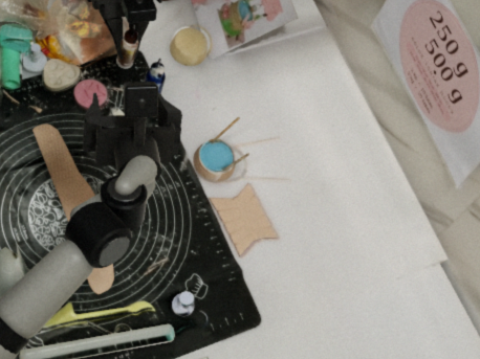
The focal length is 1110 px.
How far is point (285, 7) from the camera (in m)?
1.853
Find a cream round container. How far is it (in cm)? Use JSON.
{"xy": [186, 39], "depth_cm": 186.1}
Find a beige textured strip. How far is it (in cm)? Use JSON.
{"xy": [49, 135], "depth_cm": 176.1}
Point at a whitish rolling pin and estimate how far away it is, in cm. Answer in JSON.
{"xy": [52, 350], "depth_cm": 160.6}
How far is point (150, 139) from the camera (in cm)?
144.3
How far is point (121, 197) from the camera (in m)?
1.359
